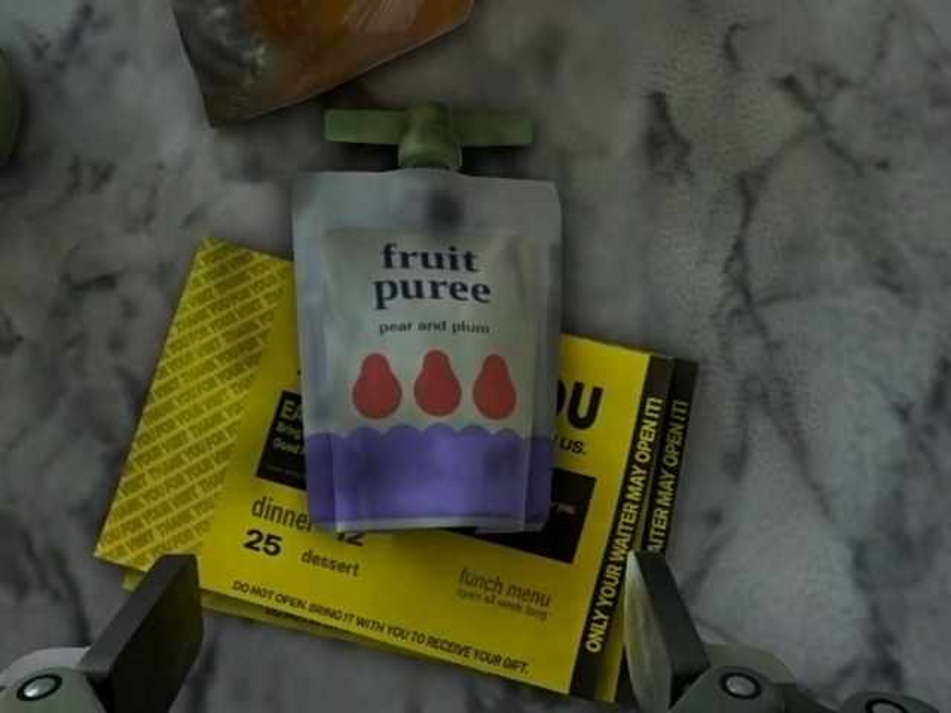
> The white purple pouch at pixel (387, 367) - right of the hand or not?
nope
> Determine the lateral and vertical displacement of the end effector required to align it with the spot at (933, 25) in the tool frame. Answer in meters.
right: 0.168 m / up: 0.125 m
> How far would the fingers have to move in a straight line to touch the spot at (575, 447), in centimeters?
around 7.9 cm
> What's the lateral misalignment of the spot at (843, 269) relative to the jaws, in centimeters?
right: 13.0 cm
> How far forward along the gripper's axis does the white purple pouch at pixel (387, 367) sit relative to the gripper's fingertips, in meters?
around 0.057 m
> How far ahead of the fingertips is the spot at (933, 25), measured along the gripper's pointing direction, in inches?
around 5.3 in
